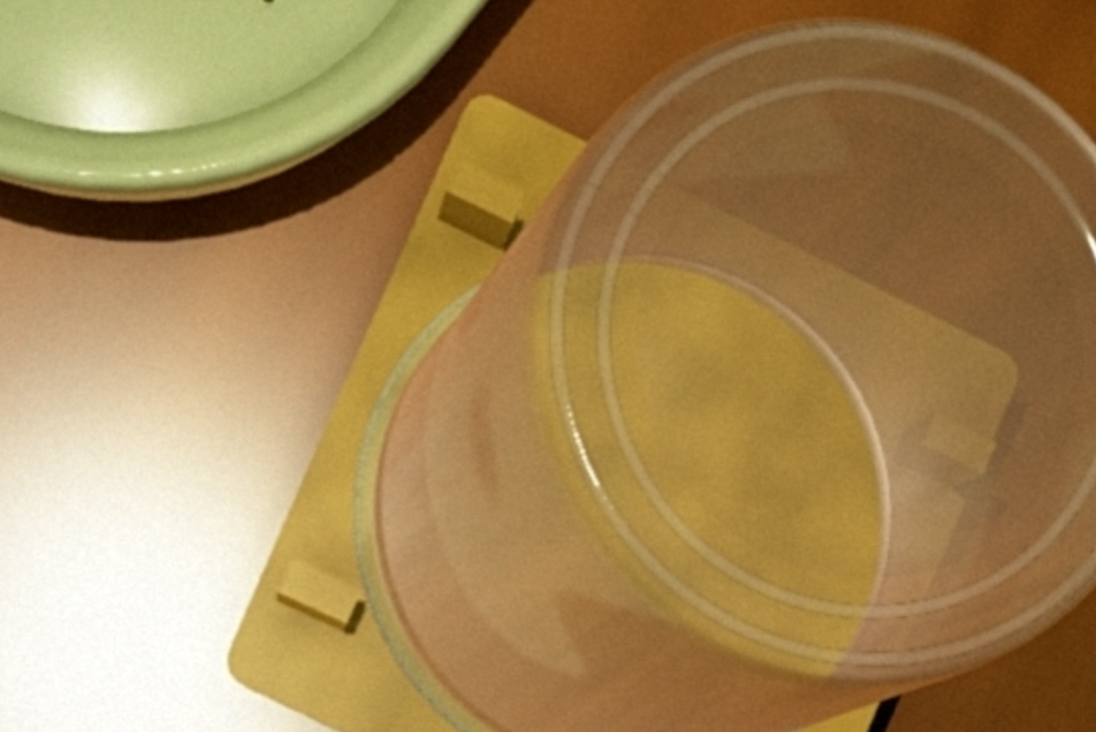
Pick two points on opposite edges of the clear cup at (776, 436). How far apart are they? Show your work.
Real size ≈ 6.6 cm
Edge pixels: (543, 202), (996, 656)
Size in the image = √((996 - 543)² + (656 - 202)²) = 641 px
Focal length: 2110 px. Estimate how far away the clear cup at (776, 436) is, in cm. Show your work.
Distance = focal length × real size / size in the image = 2110 × 6.6 / 641 = 21.7 cm
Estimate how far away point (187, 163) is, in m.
0.326
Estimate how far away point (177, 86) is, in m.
0.337
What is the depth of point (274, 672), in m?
0.351
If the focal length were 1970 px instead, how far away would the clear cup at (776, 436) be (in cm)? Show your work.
Distance = focal length × real size / size in the image = 1970 × 6.6 / 641 = 20.3 cm
